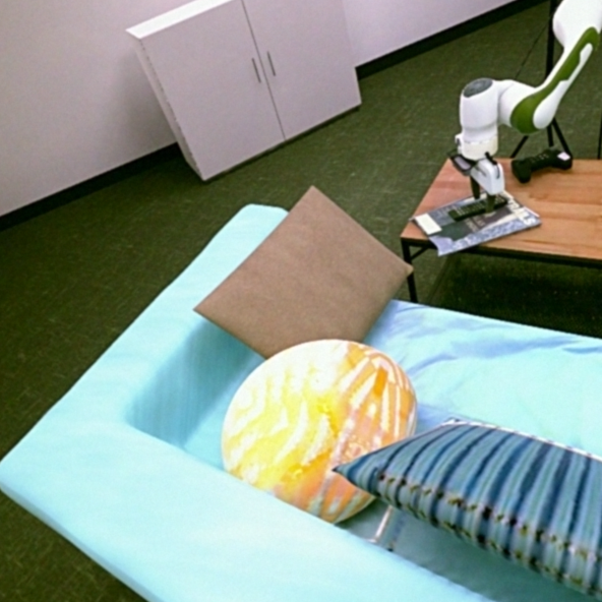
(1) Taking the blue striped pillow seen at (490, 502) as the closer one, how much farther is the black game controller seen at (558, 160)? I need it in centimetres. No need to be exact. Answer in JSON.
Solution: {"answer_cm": 89}
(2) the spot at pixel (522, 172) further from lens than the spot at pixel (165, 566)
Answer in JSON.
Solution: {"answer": true}
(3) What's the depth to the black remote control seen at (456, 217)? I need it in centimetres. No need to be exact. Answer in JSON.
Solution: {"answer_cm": 139}
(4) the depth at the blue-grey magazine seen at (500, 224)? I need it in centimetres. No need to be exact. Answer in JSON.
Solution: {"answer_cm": 134}
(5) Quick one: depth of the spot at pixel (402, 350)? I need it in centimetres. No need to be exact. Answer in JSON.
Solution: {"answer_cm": 114}
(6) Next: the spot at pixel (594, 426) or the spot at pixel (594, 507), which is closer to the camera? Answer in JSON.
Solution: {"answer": "spot at pixel (594, 507)"}
